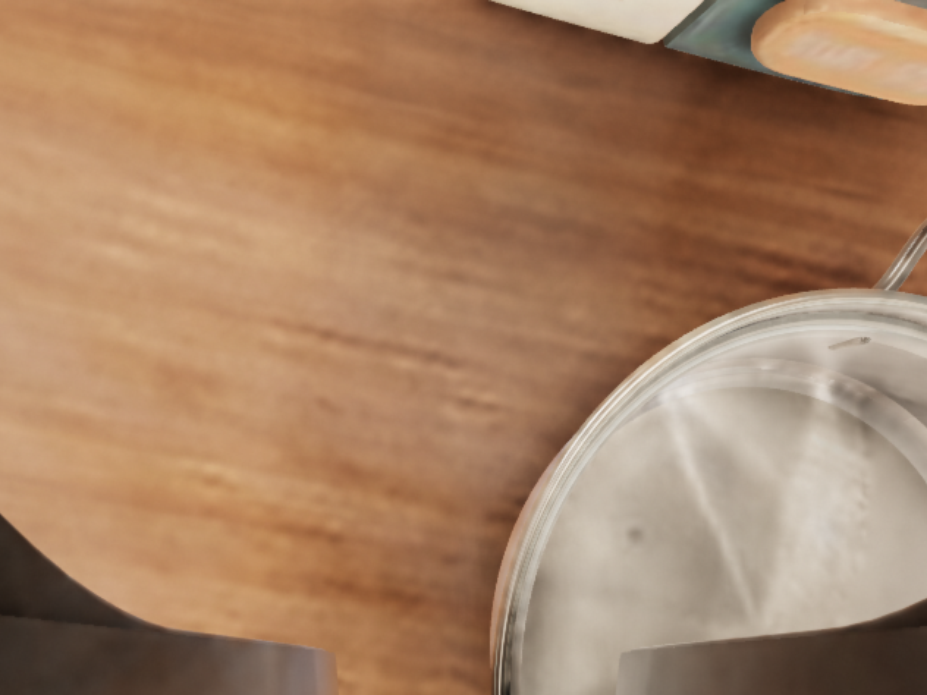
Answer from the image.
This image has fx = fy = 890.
<question>With depth held fixed, what translation aligns the gripper with pixel (415, 477), in centimeters? Leave out the unit. Count right and down as positive.</question>
<answer>[-0.9, -1.3]</answer>
<question>How far away from the viewer does pixel (656, 82) sit, in centimeters? Leave out the unit.</question>
<answer>14.7</answer>
<question>Which horizontal and vertical shift centers the end effector on pixel (656, 82), in centimeters? Leave out the unit. Positive means right and down.</question>
<answer>[+3.0, -6.6]</answer>
<question>Robot, how far forward along the gripper's axis is pixel (415, 477) from your fingertips, in centimeters? Leave out the unit.</question>
<answer>3.1</answer>
